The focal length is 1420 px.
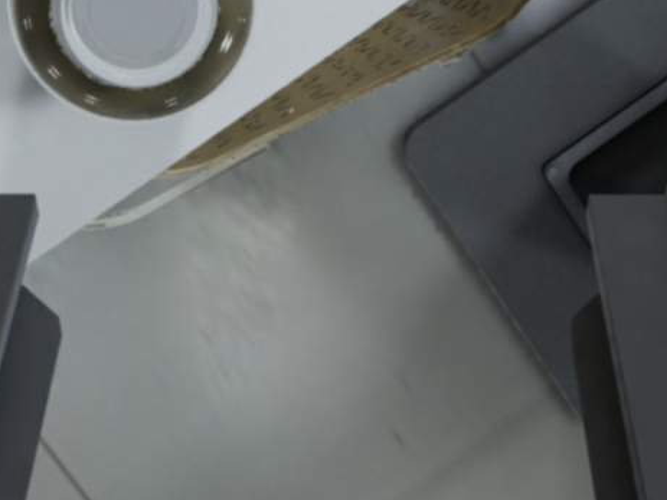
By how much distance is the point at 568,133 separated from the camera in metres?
1.524

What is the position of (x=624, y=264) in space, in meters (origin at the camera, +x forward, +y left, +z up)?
(0.125, -0.026, -0.001)

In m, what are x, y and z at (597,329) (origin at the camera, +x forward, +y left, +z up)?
(0.138, -0.026, -0.008)

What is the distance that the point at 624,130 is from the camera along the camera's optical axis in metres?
1.515

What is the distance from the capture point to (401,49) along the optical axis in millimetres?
683

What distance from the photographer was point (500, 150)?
59.73 inches

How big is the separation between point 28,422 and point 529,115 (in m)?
1.410

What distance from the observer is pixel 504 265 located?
5.065 ft

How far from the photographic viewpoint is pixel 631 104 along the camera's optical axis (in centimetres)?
151.8

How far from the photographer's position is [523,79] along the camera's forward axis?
150.5cm

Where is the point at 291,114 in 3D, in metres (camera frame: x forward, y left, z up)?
(0.658, 0.019, 0.063)

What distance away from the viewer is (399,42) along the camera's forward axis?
2.282 feet

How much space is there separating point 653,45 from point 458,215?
28.1cm

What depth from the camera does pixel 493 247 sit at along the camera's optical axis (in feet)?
5.045
